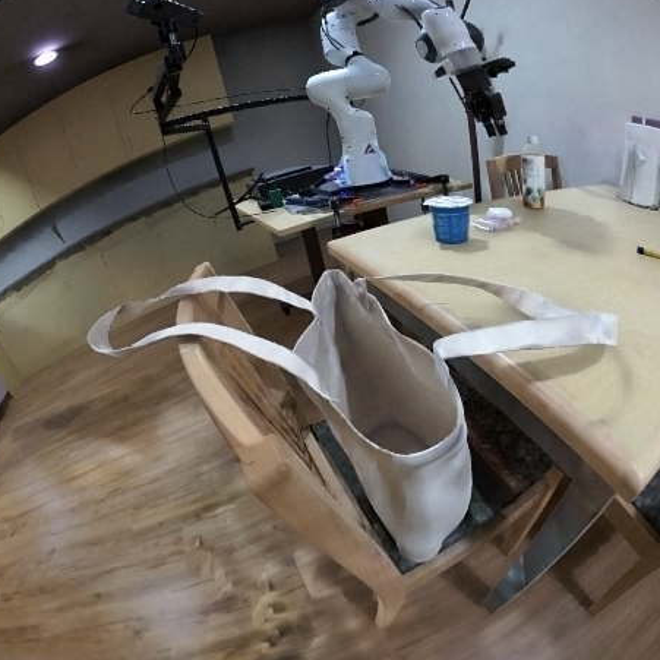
[INFO] the clear plastic bottle seen at (533, 183) range from camera: 0.748 m
[INFO] closest between the surface at (508, 38) and the white tote bag seen at (392, 387): the white tote bag seen at (392, 387)
[INFO] the white tote bag seen at (392, 387) → the clear plastic bottle seen at (533, 183) length: 0.670 m
[INFO] viewer distance to the surface at (615, 477): 0.207 m
